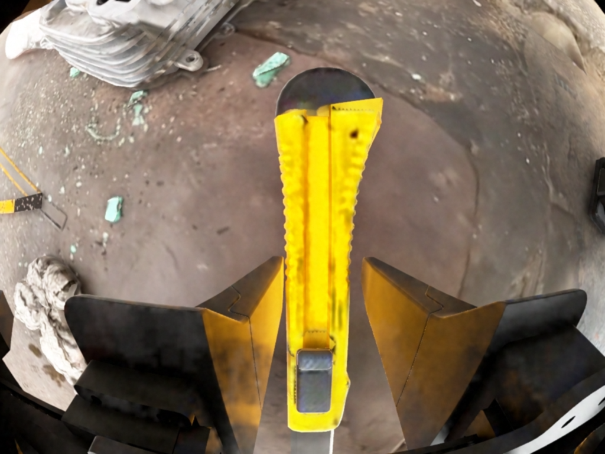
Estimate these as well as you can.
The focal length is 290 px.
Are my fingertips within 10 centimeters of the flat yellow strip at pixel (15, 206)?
No
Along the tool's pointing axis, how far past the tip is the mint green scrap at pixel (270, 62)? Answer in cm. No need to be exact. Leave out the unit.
8
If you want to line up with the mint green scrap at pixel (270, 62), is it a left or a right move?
left
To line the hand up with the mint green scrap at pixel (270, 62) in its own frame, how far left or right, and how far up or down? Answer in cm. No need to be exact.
3 left; 10 up
